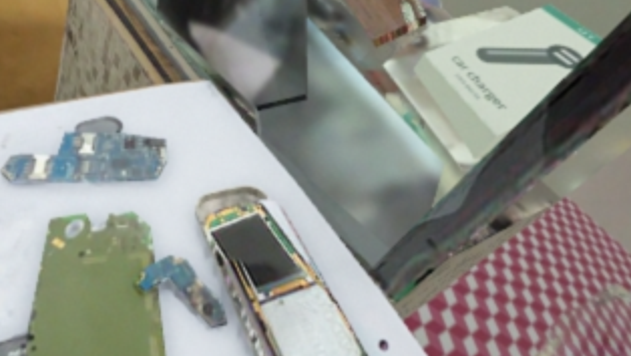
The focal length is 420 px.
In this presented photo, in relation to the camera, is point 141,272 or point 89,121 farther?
point 89,121

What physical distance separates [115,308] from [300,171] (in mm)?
156

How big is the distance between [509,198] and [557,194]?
0.46 metres

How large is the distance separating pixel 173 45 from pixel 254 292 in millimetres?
278

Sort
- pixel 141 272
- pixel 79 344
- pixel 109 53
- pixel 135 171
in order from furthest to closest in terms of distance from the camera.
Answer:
pixel 109 53 → pixel 135 171 → pixel 141 272 → pixel 79 344

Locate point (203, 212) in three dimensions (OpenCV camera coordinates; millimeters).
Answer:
(-70, 20, 248)

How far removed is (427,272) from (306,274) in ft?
0.24

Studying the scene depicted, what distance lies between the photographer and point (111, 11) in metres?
0.39

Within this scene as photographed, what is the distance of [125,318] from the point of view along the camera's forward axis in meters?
0.19

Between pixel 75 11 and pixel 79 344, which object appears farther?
pixel 75 11

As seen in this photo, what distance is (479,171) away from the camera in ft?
0.72

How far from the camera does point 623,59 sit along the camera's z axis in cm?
17.0

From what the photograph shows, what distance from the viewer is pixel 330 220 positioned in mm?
310

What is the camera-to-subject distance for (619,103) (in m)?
0.18

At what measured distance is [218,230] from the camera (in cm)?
22.8

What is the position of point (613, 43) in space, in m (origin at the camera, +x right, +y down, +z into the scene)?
(0.115, -0.054, 0.177)

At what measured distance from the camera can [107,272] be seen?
198mm
